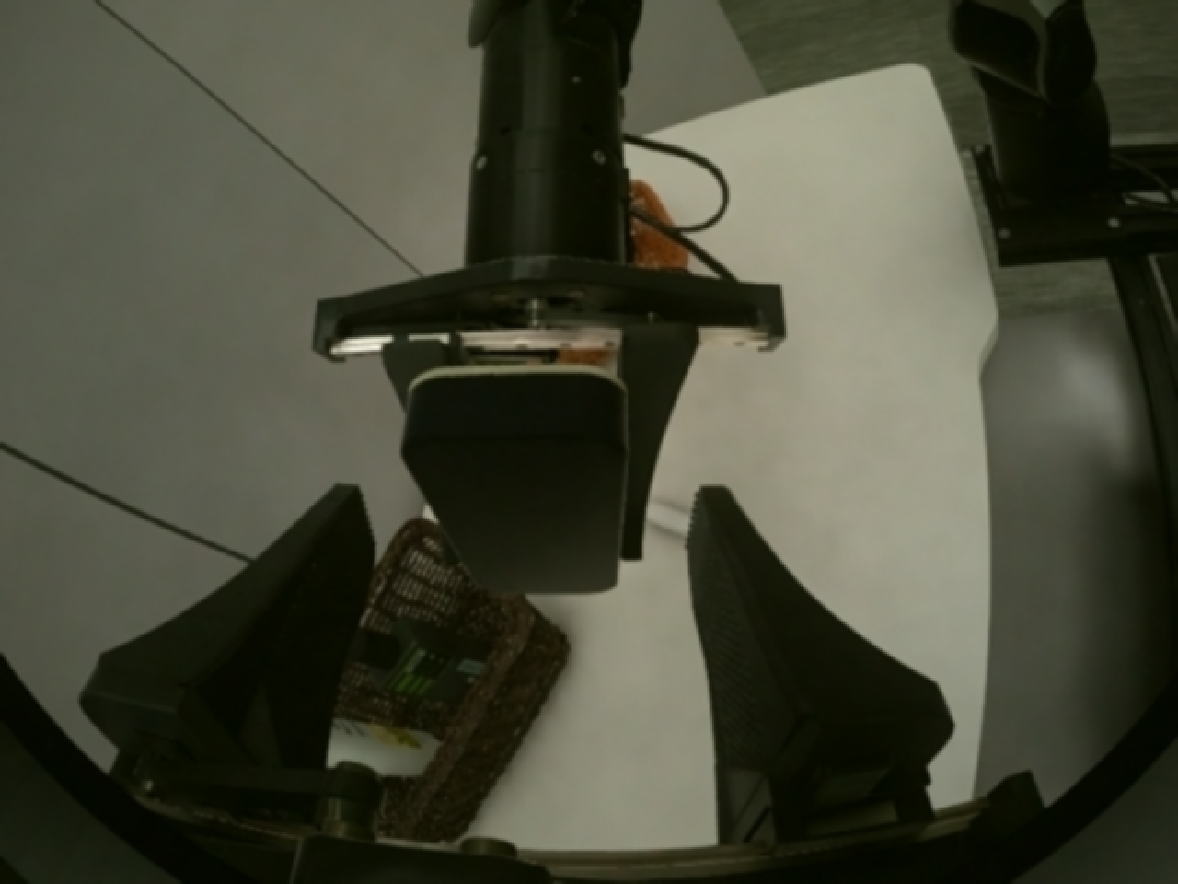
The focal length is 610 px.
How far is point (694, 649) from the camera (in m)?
0.442
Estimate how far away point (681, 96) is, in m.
1.045
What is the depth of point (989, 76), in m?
0.306
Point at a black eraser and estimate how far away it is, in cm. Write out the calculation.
Position in the image: (477, 468)
Edge pixels: (414, 479), (625, 479)
Size in pixels = 625 - 414 = 211 px
Physical size ≈ 4.9 cm
Distance from the camera = focal length * physical size / size in pixels = 610 * 4.9 / 211 = 14.2 cm
